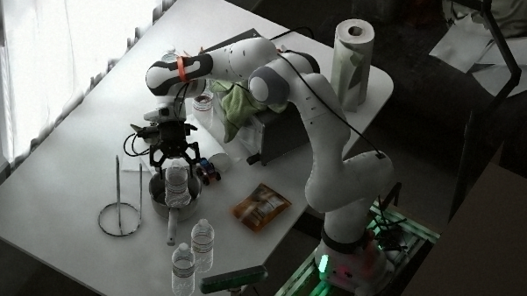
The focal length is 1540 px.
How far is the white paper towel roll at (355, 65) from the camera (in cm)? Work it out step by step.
Actual size: about 11.6 cm
Opposite edges: (332, 62), (369, 67)
Size in the image = sqrt((369 - 332)^2 + (67 - 62)^2) = 37 px
Depth = focal length * actual size / size in the image = 1540 * 11.6 / 37 = 482.8 cm
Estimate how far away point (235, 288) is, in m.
3.81
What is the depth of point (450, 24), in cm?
547.7
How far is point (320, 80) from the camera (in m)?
4.04
